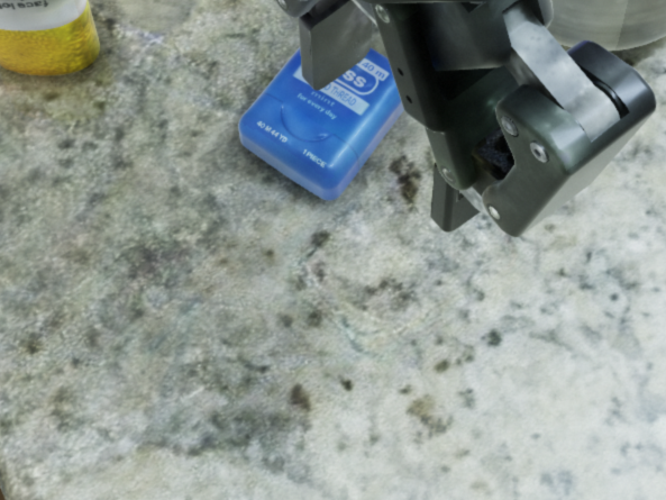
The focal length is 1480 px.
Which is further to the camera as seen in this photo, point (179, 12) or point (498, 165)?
point (179, 12)

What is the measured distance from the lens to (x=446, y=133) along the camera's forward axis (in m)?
0.361

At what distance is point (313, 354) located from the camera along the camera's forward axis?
1.540 ft

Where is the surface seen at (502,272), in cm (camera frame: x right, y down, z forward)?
(5.5, 0.7, 47.8)

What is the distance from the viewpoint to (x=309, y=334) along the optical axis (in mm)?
472

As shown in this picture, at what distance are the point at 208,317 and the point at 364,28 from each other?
0.362 ft

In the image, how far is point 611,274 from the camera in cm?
47.7

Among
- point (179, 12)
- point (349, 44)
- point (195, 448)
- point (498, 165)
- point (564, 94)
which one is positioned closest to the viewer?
point (564, 94)

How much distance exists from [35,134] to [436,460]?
0.176 meters

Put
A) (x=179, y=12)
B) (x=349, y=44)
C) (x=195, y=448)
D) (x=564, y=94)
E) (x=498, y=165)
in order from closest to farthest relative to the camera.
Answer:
(x=564, y=94)
(x=498, y=165)
(x=349, y=44)
(x=195, y=448)
(x=179, y=12)

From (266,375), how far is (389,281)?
50 mm

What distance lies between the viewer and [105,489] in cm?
45.5

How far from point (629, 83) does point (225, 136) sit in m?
0.208

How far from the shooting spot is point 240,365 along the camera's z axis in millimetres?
469

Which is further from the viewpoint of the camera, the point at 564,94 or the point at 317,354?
the point at 317,354

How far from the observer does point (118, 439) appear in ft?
1.512

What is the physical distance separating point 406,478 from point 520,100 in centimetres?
16.8

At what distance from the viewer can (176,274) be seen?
482 mm

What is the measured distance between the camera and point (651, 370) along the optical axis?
1.521 feet

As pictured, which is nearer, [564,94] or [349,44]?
[564,94]

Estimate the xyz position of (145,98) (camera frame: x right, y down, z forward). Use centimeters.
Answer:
(-6.5, -5.2, 50.8)

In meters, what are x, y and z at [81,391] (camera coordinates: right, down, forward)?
(-0.079, 0.045, 0.467)

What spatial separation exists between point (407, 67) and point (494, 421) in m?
0.153
